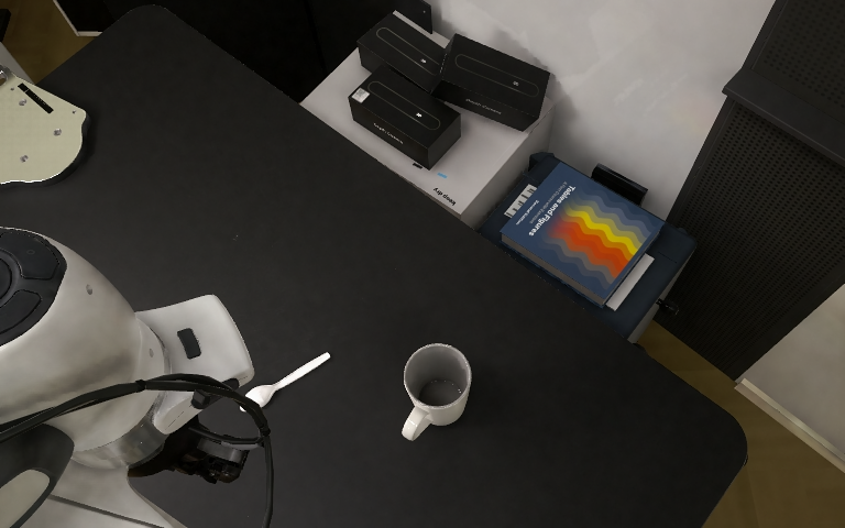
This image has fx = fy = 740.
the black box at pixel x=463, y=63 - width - 0.4 ft.
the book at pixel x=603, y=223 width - 0.8 ft.
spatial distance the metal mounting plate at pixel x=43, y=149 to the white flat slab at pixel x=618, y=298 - 3.4 ft.
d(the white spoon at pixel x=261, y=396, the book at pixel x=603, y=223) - 2.4 ft.
